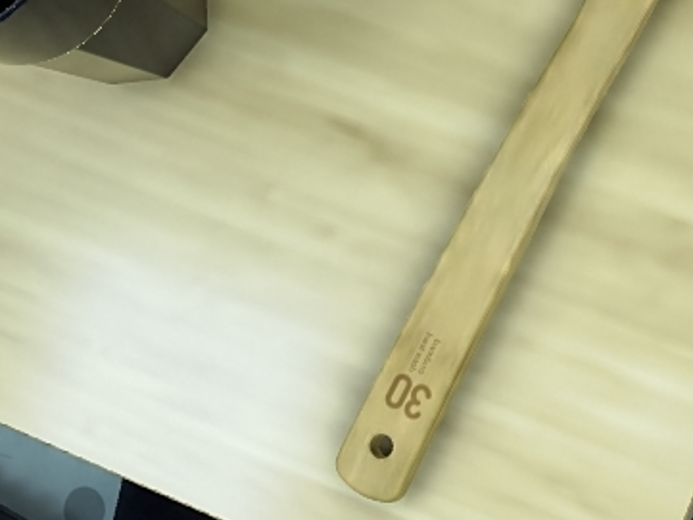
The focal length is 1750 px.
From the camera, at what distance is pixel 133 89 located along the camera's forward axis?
59.0 centimetres

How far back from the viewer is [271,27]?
578 millimetres

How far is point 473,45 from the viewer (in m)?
0.56

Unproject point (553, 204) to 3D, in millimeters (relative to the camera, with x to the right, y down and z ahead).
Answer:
(65, -17, 546)

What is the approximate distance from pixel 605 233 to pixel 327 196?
3.60 inches

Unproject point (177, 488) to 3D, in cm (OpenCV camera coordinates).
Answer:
(-5.5, 7.5, 57.4)

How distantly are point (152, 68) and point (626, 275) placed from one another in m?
0.17

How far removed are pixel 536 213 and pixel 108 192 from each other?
0.15 metres

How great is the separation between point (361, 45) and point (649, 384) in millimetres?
144

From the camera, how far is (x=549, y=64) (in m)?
0.54

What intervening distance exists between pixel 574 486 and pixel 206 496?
0.398 ft

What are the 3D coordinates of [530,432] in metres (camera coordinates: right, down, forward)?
(0.057, 0.054, 0.542)

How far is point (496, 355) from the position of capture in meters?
0.55

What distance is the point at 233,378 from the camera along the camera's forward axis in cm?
57.2

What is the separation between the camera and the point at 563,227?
0.54m

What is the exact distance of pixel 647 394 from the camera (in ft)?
1.75

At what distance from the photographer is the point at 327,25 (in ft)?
1.88
